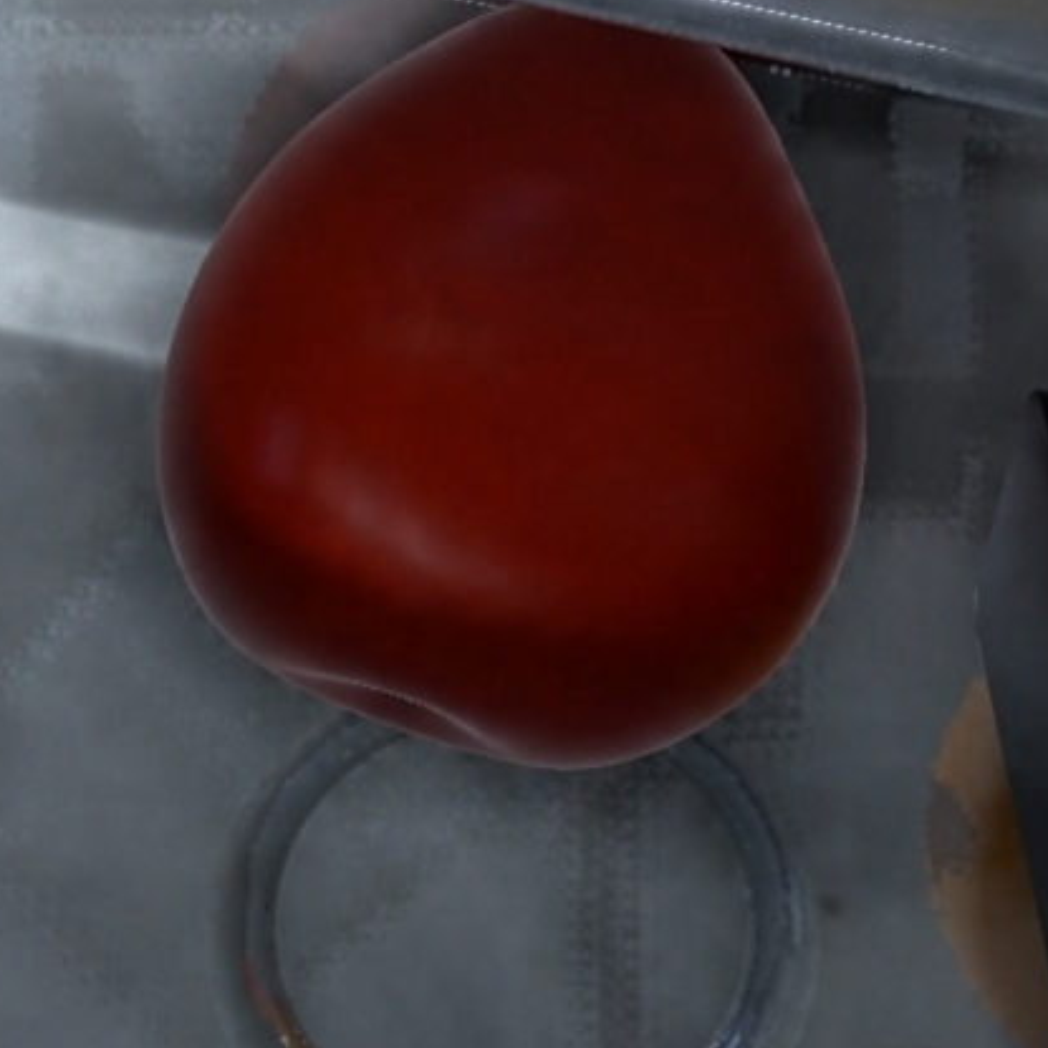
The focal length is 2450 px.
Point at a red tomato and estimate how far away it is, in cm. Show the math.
Position in the image: (428, 339)
Edges: (182, 308), (866, 460)
Size in the image = sqrt((866 - 182)**2 + (460 - 308)**2) = 701 px
Physical size ~ 4.0 cm
Depth = focal length * physical size / size in the image = 2450 * 4.0 / 701 = 14.0 cm
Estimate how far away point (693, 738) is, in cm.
17.9
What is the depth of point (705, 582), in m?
0.13
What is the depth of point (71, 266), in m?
0.17
